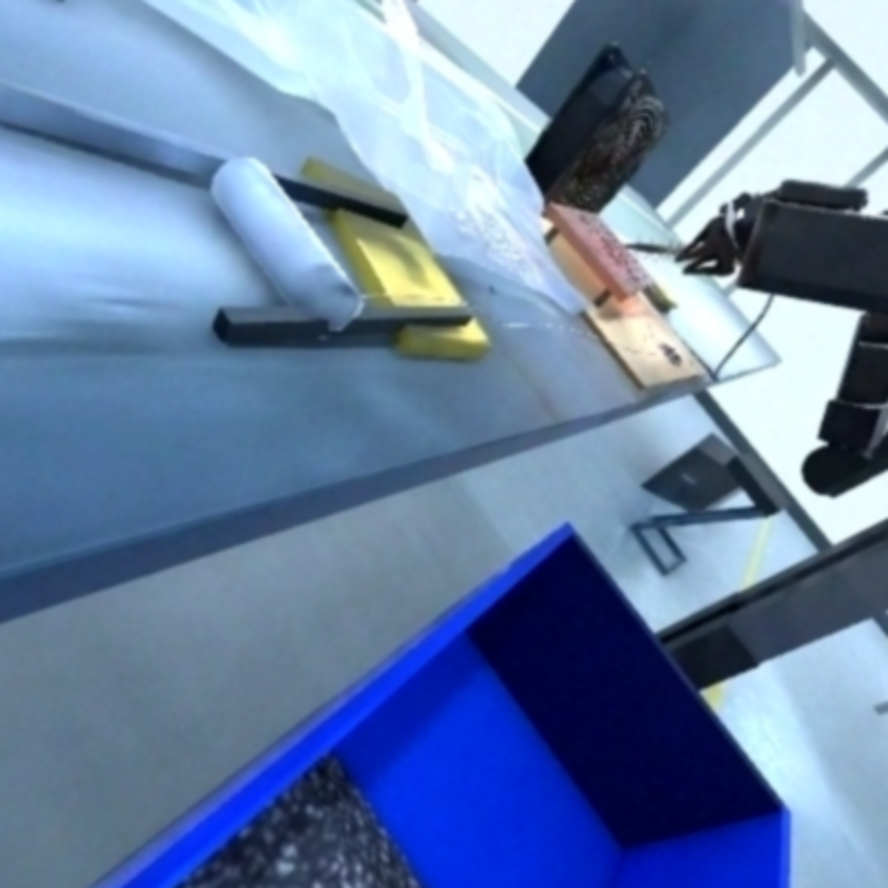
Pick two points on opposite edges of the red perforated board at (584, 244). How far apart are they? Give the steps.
True span ≈ 15.1 cm
Edge pixels: (548, 203), (629, 297)
Span in pixels = √((629 - 548)² + (297 - 203)²) = 124 px
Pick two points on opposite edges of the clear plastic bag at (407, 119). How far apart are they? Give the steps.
True span ≈ 10.8 cm
Edge pixels: (360, 158), (463, 75)
Span in pixels = √((463 - 360)² + (158 - 75)²) = 132 px
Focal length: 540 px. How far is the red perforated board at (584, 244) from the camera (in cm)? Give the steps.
Depth = focal length × true span / span in pixels = 540 × 15.1 / 124 = 65.8 cm
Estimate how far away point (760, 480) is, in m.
2.06
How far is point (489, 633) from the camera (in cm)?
71.9
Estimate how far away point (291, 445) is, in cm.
22.6
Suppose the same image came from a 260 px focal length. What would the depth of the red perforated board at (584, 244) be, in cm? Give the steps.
Depth = focal length × true span / span in pixels = 260 × 15.1 / 124 = 31.7 cm
